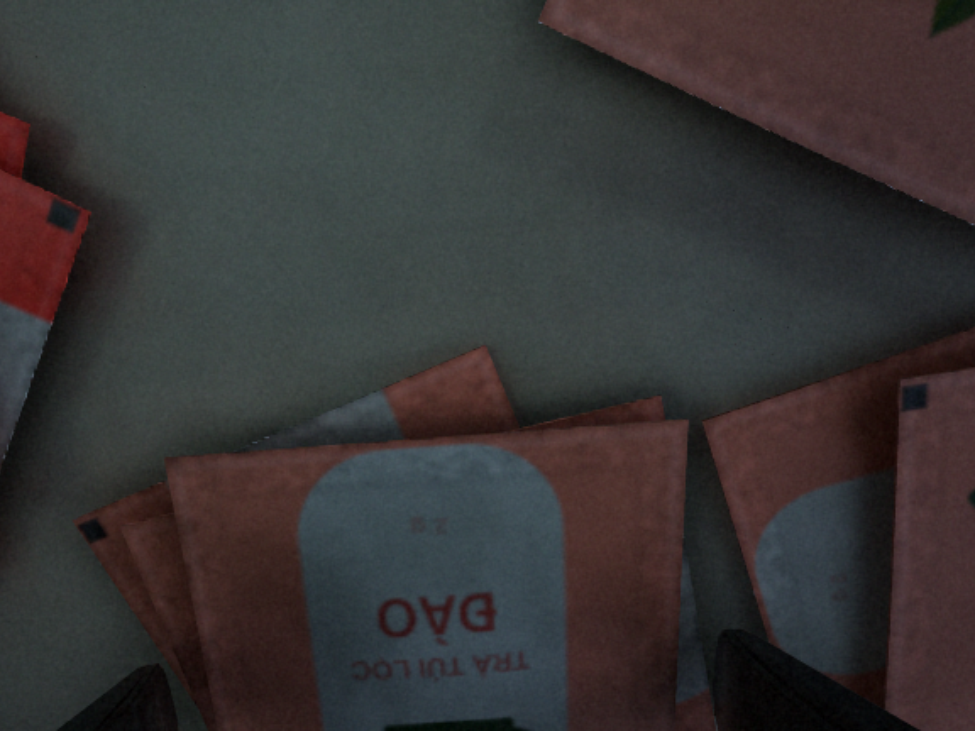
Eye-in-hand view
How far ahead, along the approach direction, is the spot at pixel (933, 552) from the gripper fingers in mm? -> about 6 mm
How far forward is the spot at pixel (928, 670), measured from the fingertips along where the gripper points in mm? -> about 5 mm
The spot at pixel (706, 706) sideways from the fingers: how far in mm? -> 41 mm to the right
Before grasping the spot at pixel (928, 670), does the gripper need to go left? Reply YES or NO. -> NO
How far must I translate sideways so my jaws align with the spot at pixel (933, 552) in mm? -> 69 mm to the right
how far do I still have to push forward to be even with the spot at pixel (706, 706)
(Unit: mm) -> about 5 mm
